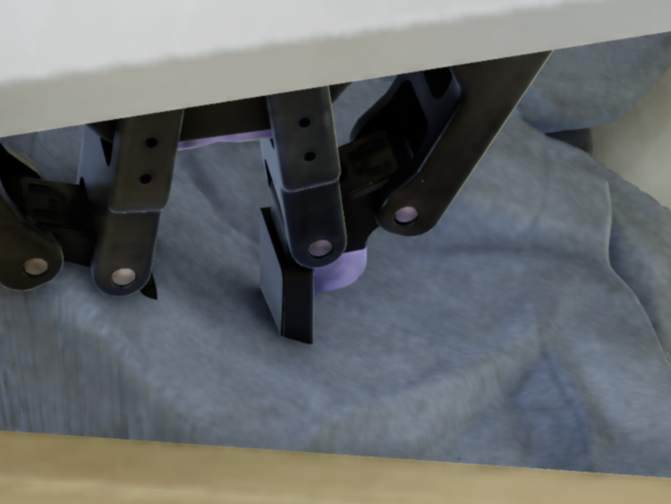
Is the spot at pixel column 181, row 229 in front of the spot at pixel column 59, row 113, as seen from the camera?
no

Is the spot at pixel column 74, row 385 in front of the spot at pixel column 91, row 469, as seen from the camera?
no

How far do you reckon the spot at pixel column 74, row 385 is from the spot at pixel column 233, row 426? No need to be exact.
Straight-line distance, the spot at pixel column 74, row 385 to the spot at pixel column 233, row 426: 4 cm.

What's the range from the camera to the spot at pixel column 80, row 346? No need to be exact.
From the viewpoint of this photo, the spot at pixel column 80, row 346 is 54 cm away.

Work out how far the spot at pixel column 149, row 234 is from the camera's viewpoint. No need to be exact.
The camera sees the spot at pixel column 149, row 234 at a depth of 53 cm.

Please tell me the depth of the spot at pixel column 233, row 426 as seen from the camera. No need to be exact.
The z-distance from the camera to the spot at pixel column 233, row 426 is 54 cm.

